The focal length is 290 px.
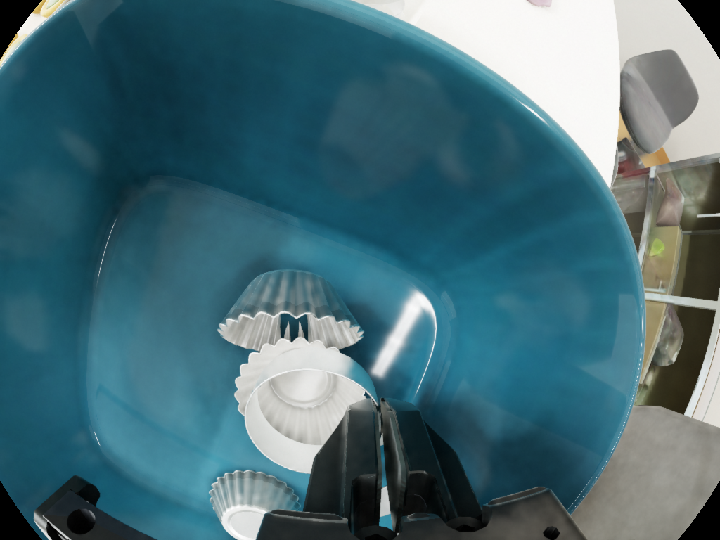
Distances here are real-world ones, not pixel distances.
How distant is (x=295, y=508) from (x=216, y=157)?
179mm

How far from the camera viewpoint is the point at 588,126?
0.156 m

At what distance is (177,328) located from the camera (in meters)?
0.114

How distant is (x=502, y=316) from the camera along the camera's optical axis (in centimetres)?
10.9

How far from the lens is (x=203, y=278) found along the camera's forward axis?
0.115m

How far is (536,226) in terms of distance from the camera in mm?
73

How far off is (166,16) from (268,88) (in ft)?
0.120

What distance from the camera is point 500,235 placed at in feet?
0.279

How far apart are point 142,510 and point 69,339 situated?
0.109 meters

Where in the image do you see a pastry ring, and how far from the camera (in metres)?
(284, 448), 0.096 metres

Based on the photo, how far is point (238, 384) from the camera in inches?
3.95

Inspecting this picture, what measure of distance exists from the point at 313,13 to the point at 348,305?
10.9cm

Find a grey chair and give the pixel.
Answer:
[649, 126]

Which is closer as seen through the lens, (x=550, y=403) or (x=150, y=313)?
(x=550, y=403)

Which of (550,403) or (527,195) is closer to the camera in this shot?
(527,195)

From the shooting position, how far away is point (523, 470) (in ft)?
0.269

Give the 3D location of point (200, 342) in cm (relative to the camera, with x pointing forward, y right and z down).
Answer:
(11.6, -7.4, 3.3)

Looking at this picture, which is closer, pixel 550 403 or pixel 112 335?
pixel 550 403

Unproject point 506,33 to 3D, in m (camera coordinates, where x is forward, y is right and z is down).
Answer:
(0.141, 0.108, -0.175)
